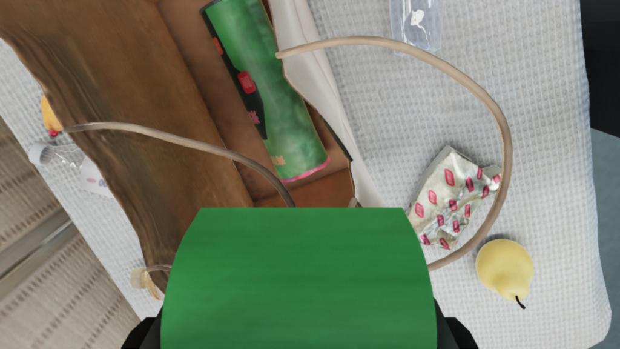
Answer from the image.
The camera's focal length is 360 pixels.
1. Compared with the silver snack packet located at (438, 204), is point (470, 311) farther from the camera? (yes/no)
Yes
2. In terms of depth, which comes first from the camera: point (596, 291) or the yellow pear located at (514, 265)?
yellow pear located at (514, 265)
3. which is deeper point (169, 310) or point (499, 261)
point (499, 261)
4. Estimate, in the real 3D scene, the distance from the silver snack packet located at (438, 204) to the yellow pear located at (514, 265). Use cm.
13.3
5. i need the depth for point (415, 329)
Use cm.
8.0
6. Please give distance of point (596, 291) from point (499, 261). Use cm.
22.6
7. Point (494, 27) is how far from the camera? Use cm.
42.2
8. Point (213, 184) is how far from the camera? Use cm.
36.5
